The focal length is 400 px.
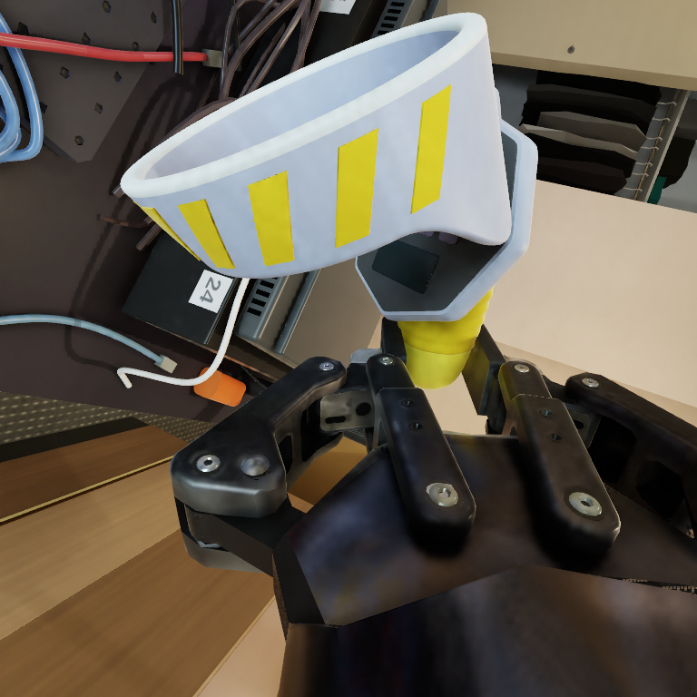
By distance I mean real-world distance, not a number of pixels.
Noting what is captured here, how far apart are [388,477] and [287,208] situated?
0.188 ft

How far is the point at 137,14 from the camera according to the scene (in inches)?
10.34

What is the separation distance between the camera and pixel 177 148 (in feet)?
0.37

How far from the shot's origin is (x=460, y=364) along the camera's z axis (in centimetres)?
15.2

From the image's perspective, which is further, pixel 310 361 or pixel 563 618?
pixel 310 361

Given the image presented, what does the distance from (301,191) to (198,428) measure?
1.88 metres

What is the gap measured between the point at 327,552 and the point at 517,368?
8.3cm

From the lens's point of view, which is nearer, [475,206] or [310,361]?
[475,206]

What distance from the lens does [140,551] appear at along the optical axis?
2.637ft

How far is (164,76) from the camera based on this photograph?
12.15 inches

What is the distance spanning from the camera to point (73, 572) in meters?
0.71

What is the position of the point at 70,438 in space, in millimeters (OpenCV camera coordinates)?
(-782, 254, 1128)

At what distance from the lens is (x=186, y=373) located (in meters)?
0.45

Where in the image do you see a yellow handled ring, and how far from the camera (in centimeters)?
(392, 165), 6.8 centimeters

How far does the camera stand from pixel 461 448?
95 mm

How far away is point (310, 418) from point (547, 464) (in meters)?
0.07

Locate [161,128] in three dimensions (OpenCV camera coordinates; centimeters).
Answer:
(-14.9, -17.6, 32.1)

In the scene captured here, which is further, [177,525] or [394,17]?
[177,525]
